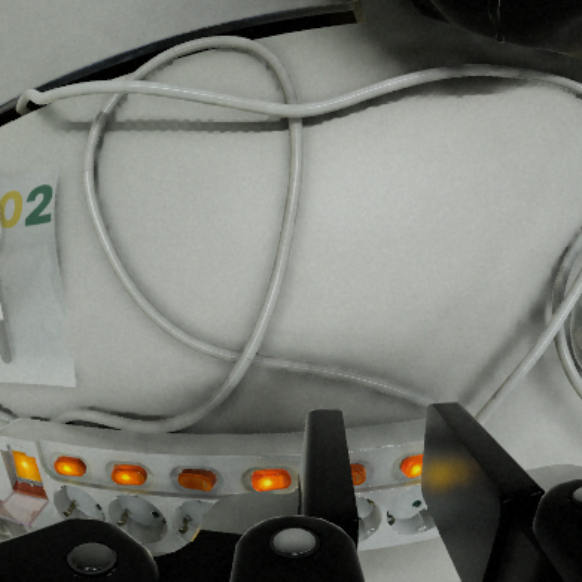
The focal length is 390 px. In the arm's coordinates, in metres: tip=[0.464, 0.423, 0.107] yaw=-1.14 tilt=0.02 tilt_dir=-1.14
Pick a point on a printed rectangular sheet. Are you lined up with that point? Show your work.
Printed rectangular sheet: pixel (23, 226)
Spot straight below the gripper: (333, 326)
Offset right in the image: about -0.212 m
Offset up in the image: about 0.060 m
Image right, in the arm's axes = (cos(yaw), sin(yaw)) = (cos(-1.14), sin(-1.14)) = (0.418, -0.909)
Image up, in the arm's axes = (-sin(yaw), cos(yaw)) = (0.909, 0.418)
Move = offset right * image right + offset up * image up = -0.212 * (0.418, -0.909) + 0.060 * (0.909, 0.418) = (-0.034, 0.218) m
Target = tip + move = (0.464, 0.423) + (-0.034, 0.218) = (0.430, 0.641) m
Length of the move = sqrt((-0.034)^2 + 0.218^2) = 0.221 m
Lined up (within 0.02 m)? 0.221 >= 0.02, so no
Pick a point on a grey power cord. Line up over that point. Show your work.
Grey power cord: pixel (238, 357)
Spot straight below the gripper: (333, 326)
Offset right in the image: about -0.055 m
Offset up in the image: about -0.016 m
Image right, in the arm's axes = (cos(yaw), sin(yaw)) = (cos(-1.14), sin(-1.14)) = (0.418, -0.909)
Image up, in the arm's axes = (-sin(yaw), cos(yaw)) = (0.909, 0.418)
Move = offset right * image right + offset up * image up = -0.055 * (0.418, -0.909) + (-0.016) * (0.909, 0.418) = (-0.038, 0.043) m
Target = tip + move = (0.464, 0.423) + (-0.038, 0.043) = (0.426, 0.466) m
Length of the move = sqrt((-0.038)^2 + 0.043^2) = 0.057 m
Lined up before the move (within 0.02 m)? 0.057 >= 0.02, so no
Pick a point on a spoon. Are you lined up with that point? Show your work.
Spoon: pixel (5, 352)
Spot straight below the gripper: (333, 326)
Offset right in the image: about -0.231 m
Offset up in the image: about -0.028 m
Image right, in the arm's axes = (cos(yaw), sin(yaw)) = (cos(-1.14), sin(-1.14)) = (0.418, -0.909)
Image up, in the arm's axes = (-sin(yaw), cos(yaw)) = (0.909, 0.418)
Move = offset right * image right + offset up * image up = -0.231 * (0.418, -0.909) + (-0.028) * (0.909, 0.418) = (-0.122, 0.198) m
Target = tip + move = (0.464, 0.423) + (-0.122, 0.198) = (0.342, 0.621) m
Length of the move = sqrt((-0.122)^2 + 0.198^2) = 0.233 m
Lined up (within 0.02 m)? 0.233 >= 0.02, so no
